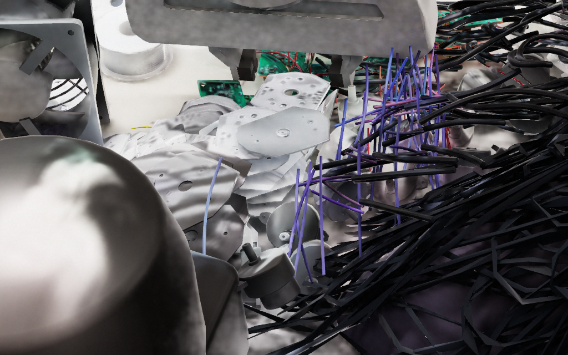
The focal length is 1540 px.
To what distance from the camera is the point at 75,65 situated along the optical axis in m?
0.98

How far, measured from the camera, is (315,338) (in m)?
0.91

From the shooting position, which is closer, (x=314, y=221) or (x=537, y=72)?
(x=314, y=221)

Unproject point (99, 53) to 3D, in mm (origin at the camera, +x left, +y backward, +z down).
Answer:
(124, -1028, -83)

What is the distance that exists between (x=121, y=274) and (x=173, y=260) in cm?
3.8

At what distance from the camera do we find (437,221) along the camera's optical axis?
850 mm

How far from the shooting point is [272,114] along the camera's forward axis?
1.00m

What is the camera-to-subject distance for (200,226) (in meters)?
0.93

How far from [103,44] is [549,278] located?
1.363 ft

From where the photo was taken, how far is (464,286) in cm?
84.6

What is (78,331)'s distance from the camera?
706mm

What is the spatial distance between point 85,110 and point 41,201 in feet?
0.94

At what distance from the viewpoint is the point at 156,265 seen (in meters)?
0.74

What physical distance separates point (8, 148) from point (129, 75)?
0.32m

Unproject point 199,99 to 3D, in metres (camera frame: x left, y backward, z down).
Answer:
(0.057, -1.044, -0.053)

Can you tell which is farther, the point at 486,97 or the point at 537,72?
the point at 537,72

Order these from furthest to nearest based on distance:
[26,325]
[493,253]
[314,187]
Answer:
[314,187] → [493,253] → [26,325]

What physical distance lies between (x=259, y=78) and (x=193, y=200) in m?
0.20

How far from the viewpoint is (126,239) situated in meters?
0.74

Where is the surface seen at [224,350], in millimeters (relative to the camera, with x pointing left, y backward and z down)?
(33, -849, 96)

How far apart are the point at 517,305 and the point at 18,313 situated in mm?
269

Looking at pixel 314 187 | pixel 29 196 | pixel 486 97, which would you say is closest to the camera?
pixel 29 196
